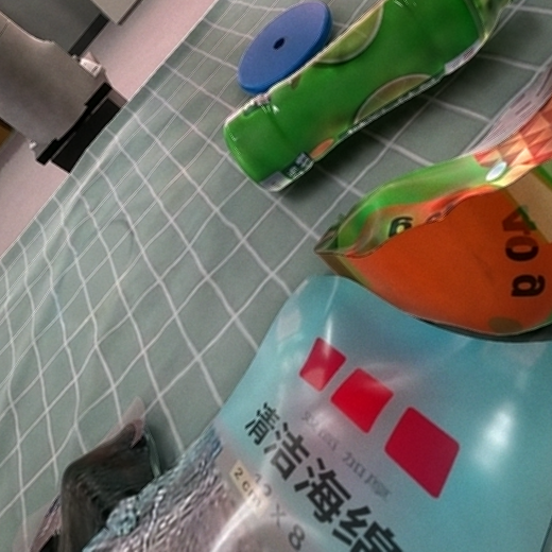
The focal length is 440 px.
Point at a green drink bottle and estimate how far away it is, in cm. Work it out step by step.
Position in the image: (421, 4)
Edge pixels: (356, 19), (413, 95)
Size in pixels = sqrt((413 - 356)**2 + (95 - 19)**2) = 95 px
Actual size ~ 5.9 cm
Depth = focal length * actual size / size in pixels = 440 * 5.9 / 95 = 27.3 cm
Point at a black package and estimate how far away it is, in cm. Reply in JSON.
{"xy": [92, 477], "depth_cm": 25.9}
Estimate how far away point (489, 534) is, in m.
0.156
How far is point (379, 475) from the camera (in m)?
0.182
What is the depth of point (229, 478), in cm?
21.3
